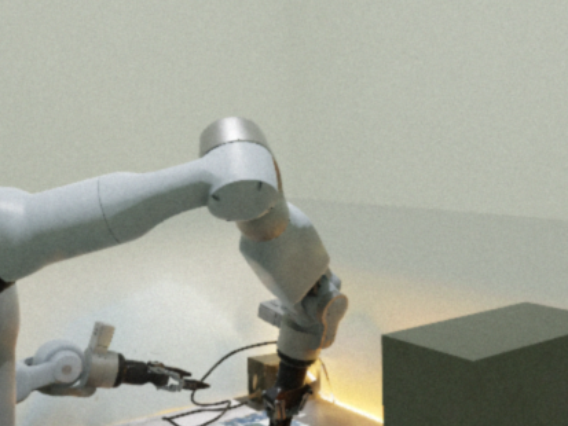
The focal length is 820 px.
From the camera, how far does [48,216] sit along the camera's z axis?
3.282ft

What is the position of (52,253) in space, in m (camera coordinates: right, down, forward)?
(-0.278, 0.050, 1.015)

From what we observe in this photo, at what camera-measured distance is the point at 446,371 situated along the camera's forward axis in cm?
97.9

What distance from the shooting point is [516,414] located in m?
0.991

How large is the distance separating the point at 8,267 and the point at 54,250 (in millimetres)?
56

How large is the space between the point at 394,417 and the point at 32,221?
0.518m

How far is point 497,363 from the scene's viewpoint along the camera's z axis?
3.162 ft

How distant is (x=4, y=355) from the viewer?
1.203m

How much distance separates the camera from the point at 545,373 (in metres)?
1.020

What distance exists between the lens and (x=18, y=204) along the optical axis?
3.320 ft

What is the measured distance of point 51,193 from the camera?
3.347 ft

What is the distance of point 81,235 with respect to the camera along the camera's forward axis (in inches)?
39.48

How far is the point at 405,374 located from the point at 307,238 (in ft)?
0.771

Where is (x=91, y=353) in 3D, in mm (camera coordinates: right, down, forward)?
(-368, 271, 1595)

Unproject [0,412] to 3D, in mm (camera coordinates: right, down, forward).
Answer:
(-408, 290, 1206)
